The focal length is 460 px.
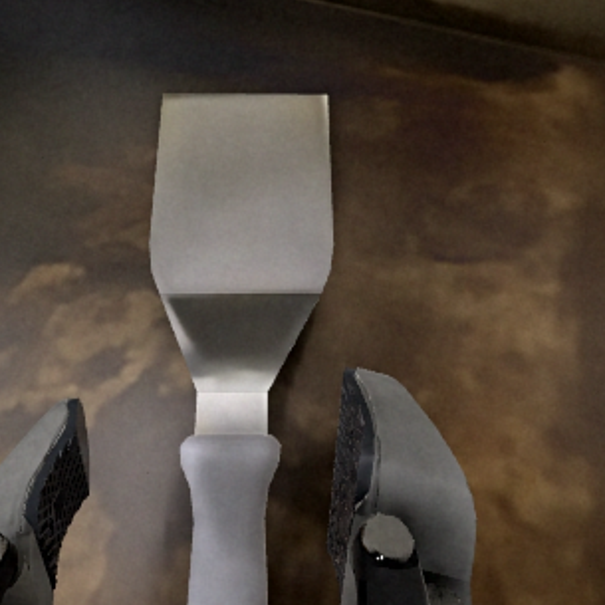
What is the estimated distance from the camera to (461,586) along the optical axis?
0.282ft

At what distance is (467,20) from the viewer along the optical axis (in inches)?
12.28

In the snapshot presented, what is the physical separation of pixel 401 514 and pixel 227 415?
102 mm

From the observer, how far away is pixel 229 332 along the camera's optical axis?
0.678 ft

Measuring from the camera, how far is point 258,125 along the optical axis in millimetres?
265

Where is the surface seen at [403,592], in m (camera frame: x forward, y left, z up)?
(0.068, -0.013, -0.039)

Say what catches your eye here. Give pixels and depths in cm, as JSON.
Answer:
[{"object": "white handled metal spatula", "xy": [213, 167], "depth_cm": 25.4}]

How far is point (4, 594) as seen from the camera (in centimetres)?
7.5

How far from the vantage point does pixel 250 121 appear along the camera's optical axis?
0.873 feet

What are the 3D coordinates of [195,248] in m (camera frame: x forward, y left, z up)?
(0.237, 0.059, 0.030)

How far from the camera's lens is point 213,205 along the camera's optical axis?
0.25 m

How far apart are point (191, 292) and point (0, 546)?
0.16m

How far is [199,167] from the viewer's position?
0.25 m

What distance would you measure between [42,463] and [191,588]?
0.09 metres

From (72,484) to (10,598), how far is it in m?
0.03
